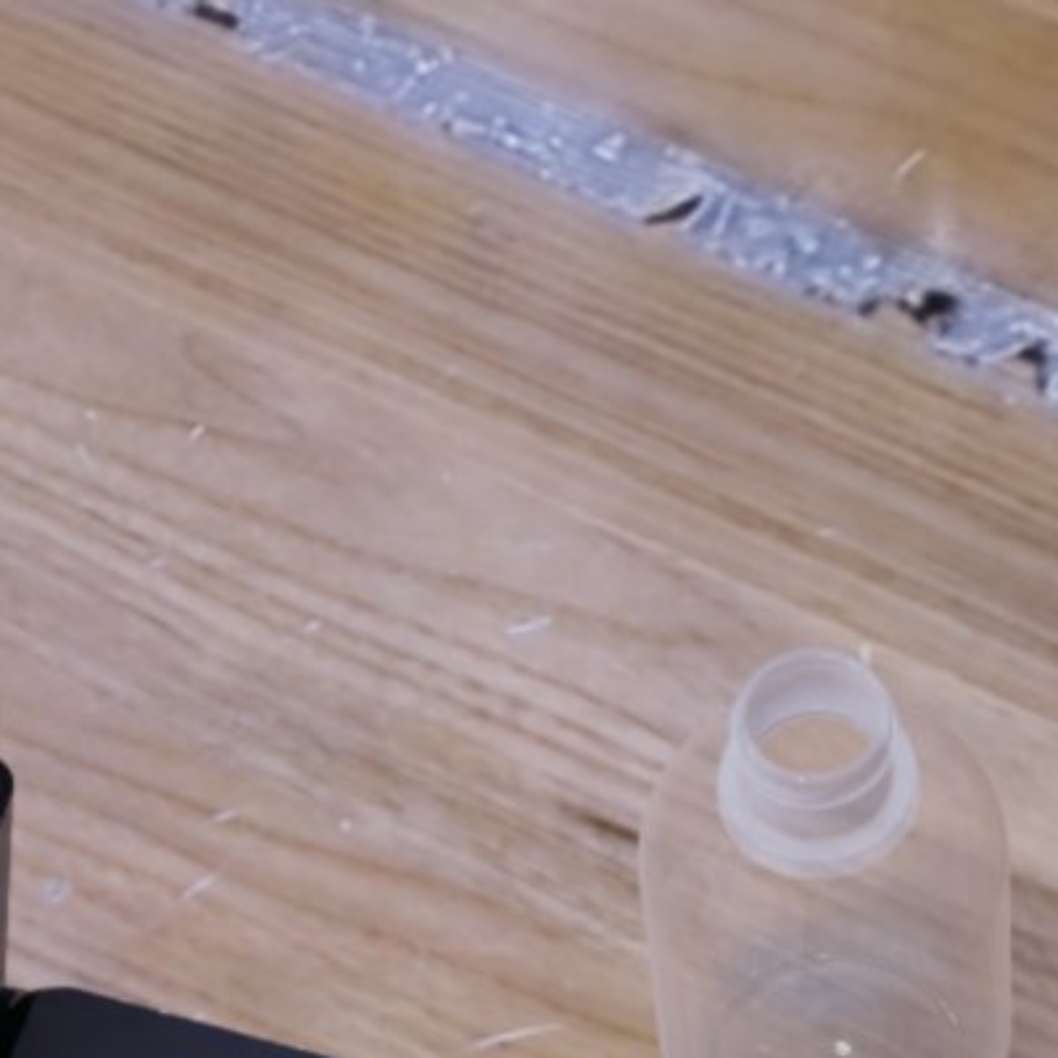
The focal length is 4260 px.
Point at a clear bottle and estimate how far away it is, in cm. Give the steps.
Location: (766, 1001)
Opposite edges: (646, 936), (1010, 913)
Apparent span = sqrt((1010 - 646)**2 + (936 - 913)**2) = 365 px
Real span ~ 6.1 cm
Depth = focal length * real span / apparent span = 4260 * 6.1 / 365 = 71.2 cm
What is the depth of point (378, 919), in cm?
81.2
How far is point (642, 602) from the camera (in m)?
0.842
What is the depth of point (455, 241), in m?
0.883
